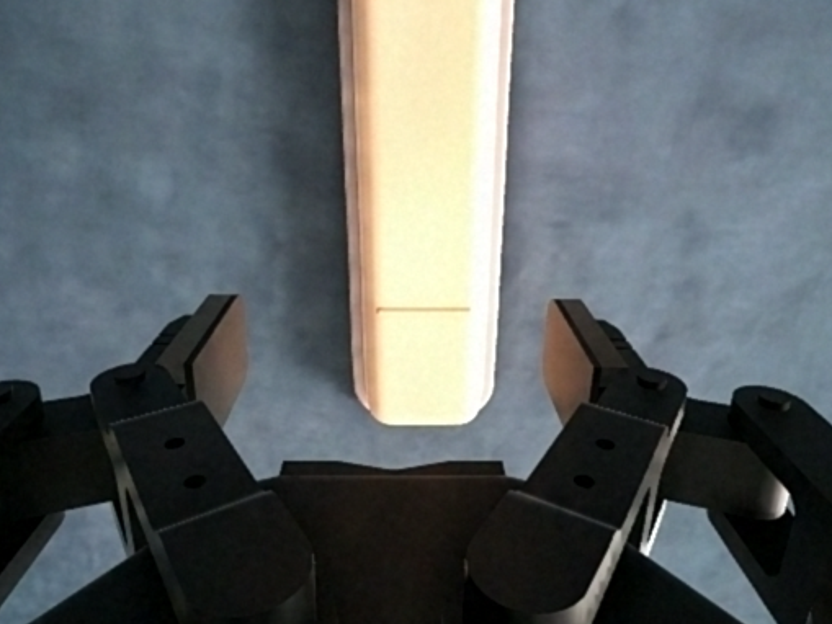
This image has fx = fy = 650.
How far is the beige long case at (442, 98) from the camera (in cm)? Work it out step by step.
Real size ≈ 5.2 cm
Edges: (342, 98), (508, 98)
Size in pixels = 508 - 342 = 166 px
Distance from the camera = focal length * real size / size in pixels = 650 * 5.2 / 166 = 20.4 cm
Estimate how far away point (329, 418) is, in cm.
25.5
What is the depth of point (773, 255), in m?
0.233
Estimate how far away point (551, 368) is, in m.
0.150
